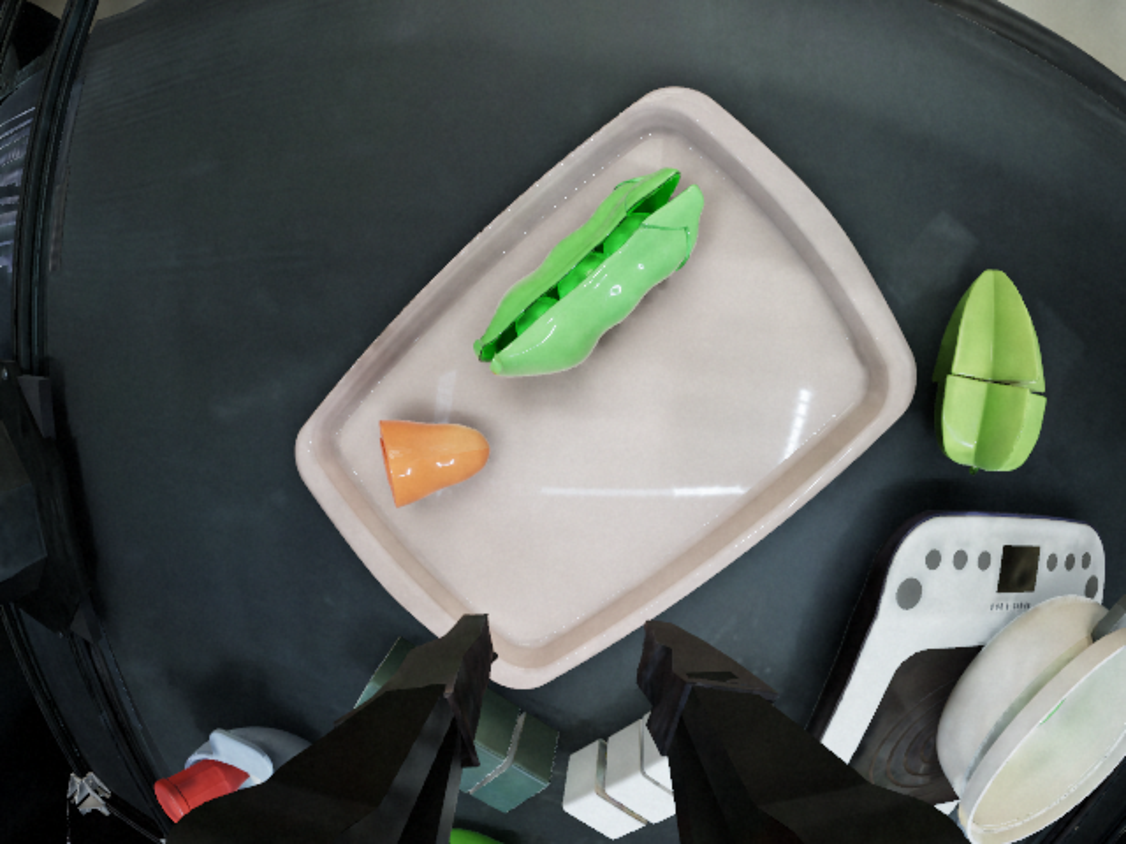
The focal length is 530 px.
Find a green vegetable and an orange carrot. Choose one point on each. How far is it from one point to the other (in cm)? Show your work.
Green vegetable: at (583, 303), depth ≈ 16.0 cm
Orange carrot: at (405, 447), depth ≈ 17.6 cm
Gap across the image ≈ 7.6 cm
Depth gap = 17.6 − 16.0 = 1.6 cm
Total distance = √(gap across the image² + depth gap²) = √(7.6² + 1.6²) = 7.8 cm
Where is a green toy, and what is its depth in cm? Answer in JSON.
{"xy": [982, 422], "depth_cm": 14.6}
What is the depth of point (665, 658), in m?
0.090
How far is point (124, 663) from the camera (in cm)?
27.4
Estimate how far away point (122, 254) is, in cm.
20.6
